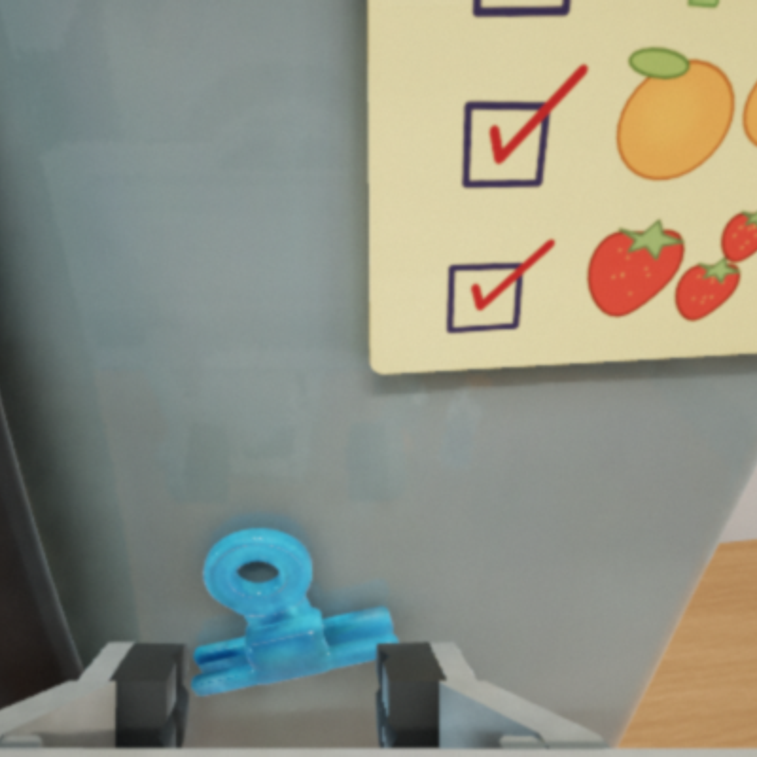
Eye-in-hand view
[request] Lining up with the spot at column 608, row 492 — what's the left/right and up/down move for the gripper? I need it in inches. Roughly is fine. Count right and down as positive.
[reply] (3, -1)
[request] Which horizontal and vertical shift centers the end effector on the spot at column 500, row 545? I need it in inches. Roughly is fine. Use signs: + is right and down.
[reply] (2, -1)
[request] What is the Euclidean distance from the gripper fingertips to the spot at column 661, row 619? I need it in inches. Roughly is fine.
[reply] 4
